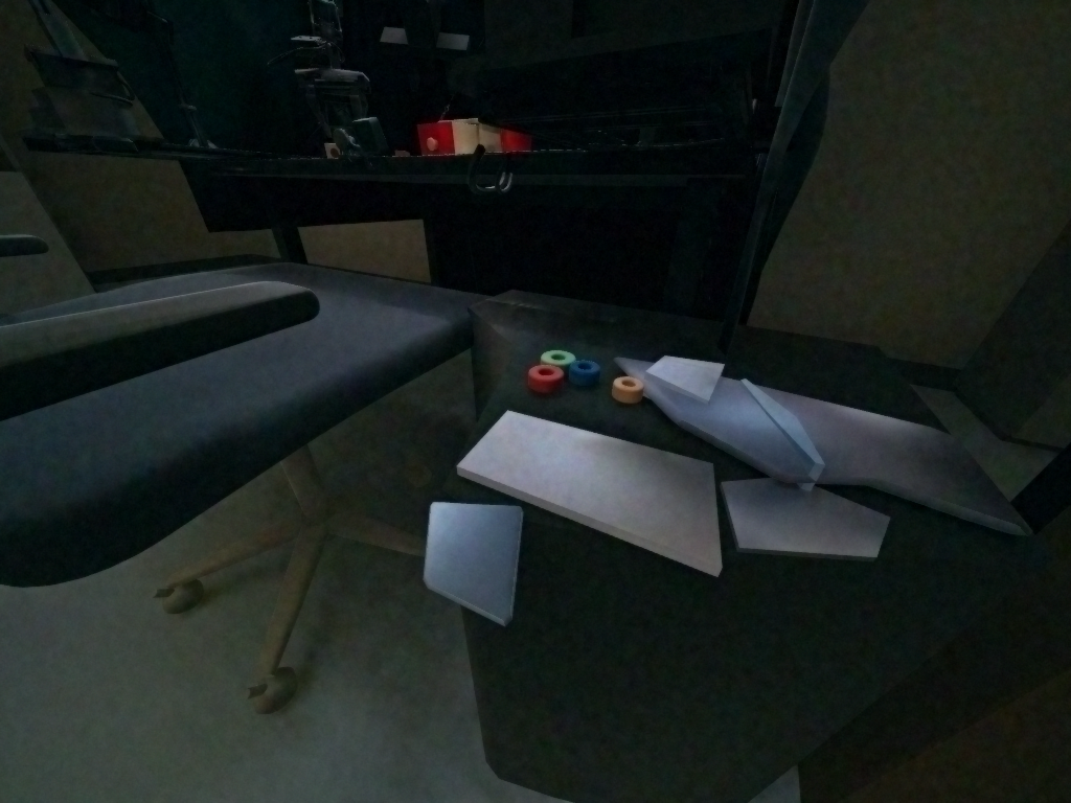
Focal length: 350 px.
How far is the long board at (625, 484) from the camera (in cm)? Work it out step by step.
True span ~ 16.1 cm
Edges: (488, 431), (718, 521)
Span in the image = sqrt((718 - 488)**2 + (521 - 431)**2) = 247 px
Depth = focal length * true span / span in the image = 350 * 16.1 / 247 = 22.8 cm
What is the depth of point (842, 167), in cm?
138.9
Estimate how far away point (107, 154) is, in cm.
71.9
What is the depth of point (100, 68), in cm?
61.9
